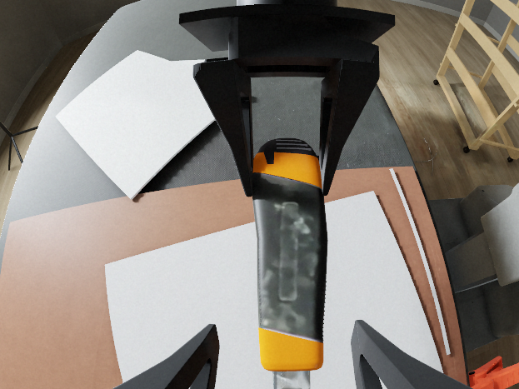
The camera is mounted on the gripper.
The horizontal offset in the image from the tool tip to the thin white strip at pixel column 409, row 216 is 13 cm right.
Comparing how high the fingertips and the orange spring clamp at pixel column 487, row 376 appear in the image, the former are higher.
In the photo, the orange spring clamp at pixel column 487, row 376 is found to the right of the gripper.
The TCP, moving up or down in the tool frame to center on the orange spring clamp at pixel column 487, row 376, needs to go 14 cm down.
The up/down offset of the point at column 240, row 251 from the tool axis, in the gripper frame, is 3 cm down.
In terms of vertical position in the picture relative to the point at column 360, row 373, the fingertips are further up.
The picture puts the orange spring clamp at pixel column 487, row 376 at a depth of 20 cm.
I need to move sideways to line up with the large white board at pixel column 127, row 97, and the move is 24 cm left.
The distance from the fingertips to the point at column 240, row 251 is 14 cm.
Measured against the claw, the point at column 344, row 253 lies right.
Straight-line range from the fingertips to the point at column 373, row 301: 14 cm.
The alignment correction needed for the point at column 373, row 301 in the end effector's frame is 8 cm right and 7 cm down.
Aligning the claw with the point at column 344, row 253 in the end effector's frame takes 5 cm right and 3 cm down.
